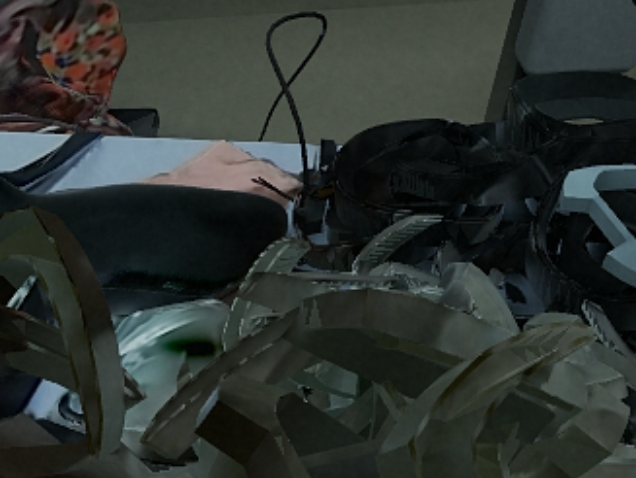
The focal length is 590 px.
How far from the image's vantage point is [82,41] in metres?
1.021

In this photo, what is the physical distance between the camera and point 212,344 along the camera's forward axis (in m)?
0.461

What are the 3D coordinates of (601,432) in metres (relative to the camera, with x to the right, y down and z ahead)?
(0.091, 0.064, 0.211)

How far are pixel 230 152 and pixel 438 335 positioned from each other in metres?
0.508

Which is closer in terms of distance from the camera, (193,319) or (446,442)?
(446,442)

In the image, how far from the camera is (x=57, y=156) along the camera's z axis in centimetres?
62.6

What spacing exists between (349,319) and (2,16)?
103.1 cm

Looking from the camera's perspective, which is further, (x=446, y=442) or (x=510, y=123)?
(x=510, y=123)

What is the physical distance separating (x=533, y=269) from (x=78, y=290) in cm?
38.3

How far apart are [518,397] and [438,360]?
0.035 metres

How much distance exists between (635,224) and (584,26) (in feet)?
1.905

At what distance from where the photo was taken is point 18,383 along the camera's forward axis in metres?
0.438

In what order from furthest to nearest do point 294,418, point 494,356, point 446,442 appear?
point 294,418 → point 494,356 → point 446,442

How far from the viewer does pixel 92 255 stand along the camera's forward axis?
45.7cm

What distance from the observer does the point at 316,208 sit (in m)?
0.569

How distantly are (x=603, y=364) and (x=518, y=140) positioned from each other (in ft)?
0.857

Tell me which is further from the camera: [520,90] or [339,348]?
[520,90]

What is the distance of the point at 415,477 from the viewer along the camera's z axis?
13.6 centimetres

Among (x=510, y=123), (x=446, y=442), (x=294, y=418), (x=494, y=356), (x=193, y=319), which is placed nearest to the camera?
(x=446, y=442)

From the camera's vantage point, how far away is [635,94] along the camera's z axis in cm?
59.6

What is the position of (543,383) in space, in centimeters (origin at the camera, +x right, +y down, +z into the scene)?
(7.1, 4.7, 20.4)

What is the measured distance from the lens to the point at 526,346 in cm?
20.2

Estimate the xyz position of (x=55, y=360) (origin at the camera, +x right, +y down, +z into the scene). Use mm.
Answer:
(-90, 42, 188)
